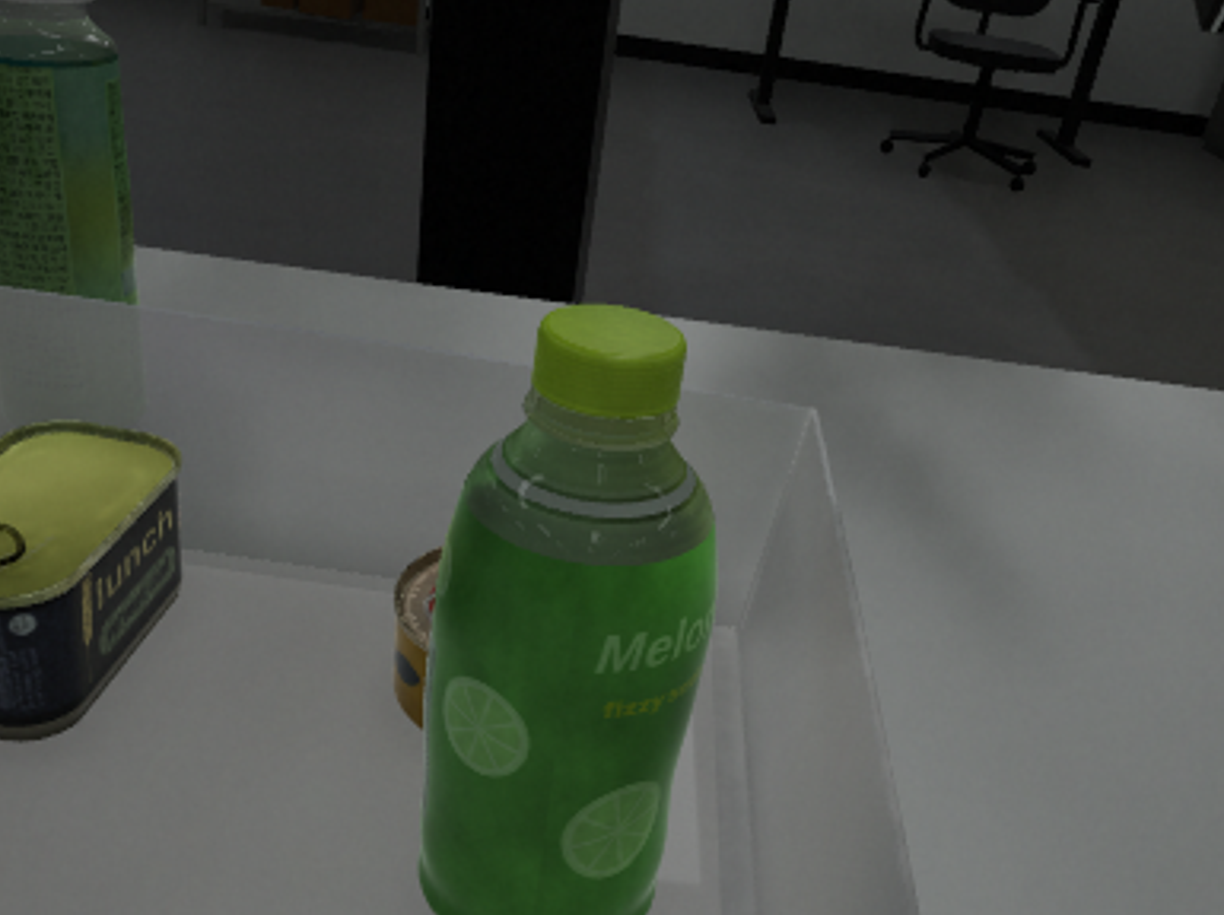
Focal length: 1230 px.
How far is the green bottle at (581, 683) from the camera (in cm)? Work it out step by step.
Real span ≈ 6.0 cm
Endpoints: (426, 659), (695, 701)
Apparent span = √((695 - 426)² + (701 - 659)²) = 272 px
Distance from the camera = focal length · real span / apparent span = 1230 · 6.0 / 272 = 27.1 cm
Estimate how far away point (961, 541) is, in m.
0.520
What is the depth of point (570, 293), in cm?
114.4
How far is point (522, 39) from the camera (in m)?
1.026
